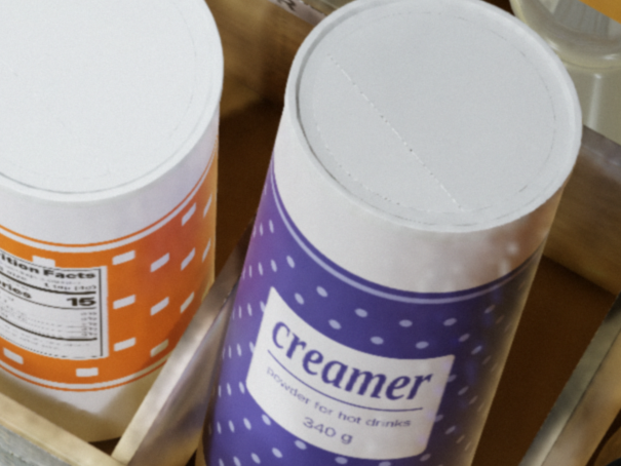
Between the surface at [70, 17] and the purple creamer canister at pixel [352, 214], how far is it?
0.3 feet

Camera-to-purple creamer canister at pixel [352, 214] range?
4.4 feet

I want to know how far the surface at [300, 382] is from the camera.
4.6 feet

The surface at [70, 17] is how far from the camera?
4.5 feet

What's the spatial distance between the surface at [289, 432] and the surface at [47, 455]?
0.2 feet

